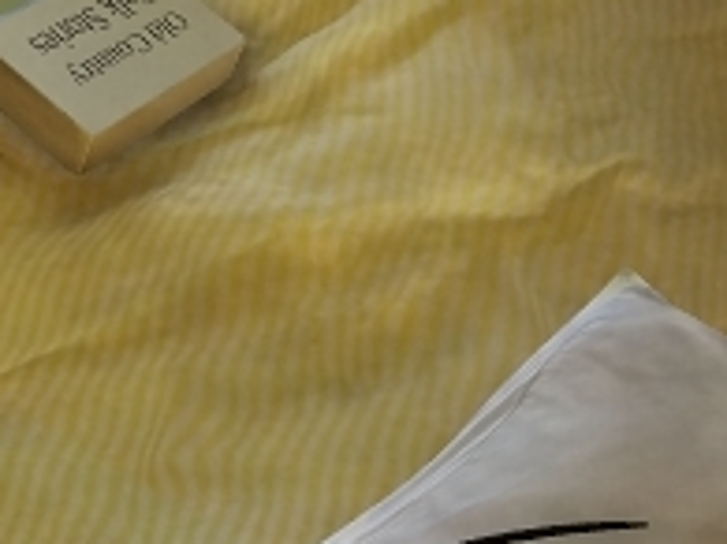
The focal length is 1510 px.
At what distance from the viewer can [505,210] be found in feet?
2.401

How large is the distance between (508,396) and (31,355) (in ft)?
0.689

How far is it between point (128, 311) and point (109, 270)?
22 millimetres

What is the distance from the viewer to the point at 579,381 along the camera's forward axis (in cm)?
50.6

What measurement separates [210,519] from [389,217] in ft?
0.541

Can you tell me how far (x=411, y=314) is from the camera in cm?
68.1

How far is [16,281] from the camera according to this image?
63.7 centimetres

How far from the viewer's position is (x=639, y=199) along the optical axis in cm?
74.8

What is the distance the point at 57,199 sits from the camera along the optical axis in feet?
2.205

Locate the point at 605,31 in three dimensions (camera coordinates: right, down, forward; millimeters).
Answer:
(120, -121, 775)

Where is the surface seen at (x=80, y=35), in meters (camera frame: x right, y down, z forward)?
(-0.133, -0.111, 0.695)

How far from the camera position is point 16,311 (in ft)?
2.068

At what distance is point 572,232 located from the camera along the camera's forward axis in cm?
73.2

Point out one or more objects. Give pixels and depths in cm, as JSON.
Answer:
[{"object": "paperback book", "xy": [54, 24], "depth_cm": 69.3}]
